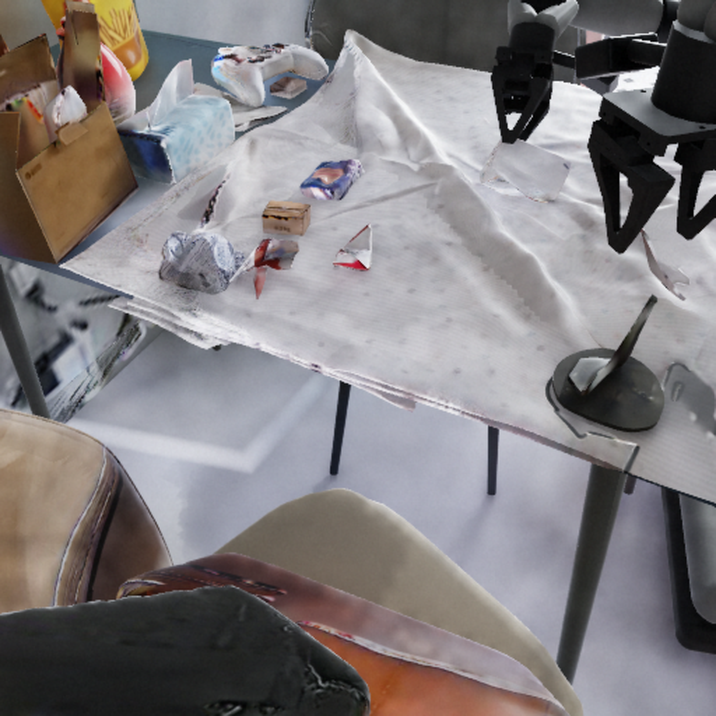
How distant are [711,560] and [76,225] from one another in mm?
1000

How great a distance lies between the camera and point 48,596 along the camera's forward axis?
589 mm

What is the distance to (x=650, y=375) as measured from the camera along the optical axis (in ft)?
2.083

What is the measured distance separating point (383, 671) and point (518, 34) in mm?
733

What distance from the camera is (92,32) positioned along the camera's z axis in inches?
31.99

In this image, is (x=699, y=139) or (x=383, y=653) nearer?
(x=699, y=139)

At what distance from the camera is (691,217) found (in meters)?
0.533

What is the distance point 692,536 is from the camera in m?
1.167

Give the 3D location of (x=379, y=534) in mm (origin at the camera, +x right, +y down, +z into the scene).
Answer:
(25, 204, 857)

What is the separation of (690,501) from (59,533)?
0.997 meters

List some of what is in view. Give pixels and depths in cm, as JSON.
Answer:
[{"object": "black stand", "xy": [636, 389], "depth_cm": 62.3}, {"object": "light blue tissue pack", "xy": [188, 137], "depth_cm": 90.9}]

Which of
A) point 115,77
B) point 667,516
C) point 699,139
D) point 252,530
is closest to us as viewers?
point 699,139

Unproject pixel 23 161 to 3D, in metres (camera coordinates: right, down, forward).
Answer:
(-0.372, -0.218, 0.824)

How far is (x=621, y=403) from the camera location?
0.613m

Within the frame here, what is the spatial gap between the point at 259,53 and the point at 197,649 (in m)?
0.919

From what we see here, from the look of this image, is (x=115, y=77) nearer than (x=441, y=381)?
No

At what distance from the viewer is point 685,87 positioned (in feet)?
1.438

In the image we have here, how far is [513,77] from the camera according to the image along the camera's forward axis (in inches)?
34.07
